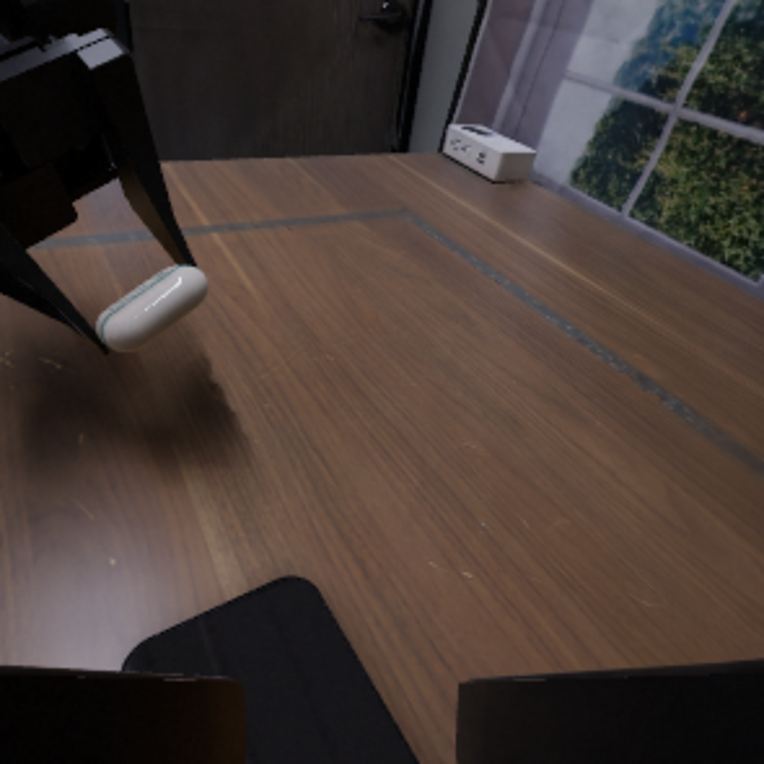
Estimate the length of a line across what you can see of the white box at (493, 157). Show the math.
Physical size ≈ 15.3 cm
Endpoints: (445, 136), (530, 174)
Size in pixels = √((530 − 445)² + (174 − 136)²) = 93 px
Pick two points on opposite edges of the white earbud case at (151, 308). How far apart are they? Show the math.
Physical size ≈ 5.8 cm
Endpoints: (103, 342), (201, 274)
Size in pixels = √((201 − 103)² + (342 − 274)²) = 119 px
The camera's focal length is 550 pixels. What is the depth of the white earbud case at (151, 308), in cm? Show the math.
Distance from the camera = focal length × physical size / size in pixels = 550 × 5.8 / 119 = 26.8 cm
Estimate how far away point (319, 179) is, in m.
0.747
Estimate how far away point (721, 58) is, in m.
0.625
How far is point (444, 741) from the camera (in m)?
0.226
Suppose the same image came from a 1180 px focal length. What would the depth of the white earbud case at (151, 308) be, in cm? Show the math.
Distance from the camera = focal length × physical size / size in pixels = 1180 × 5.8 / 119 = 57.5 cm
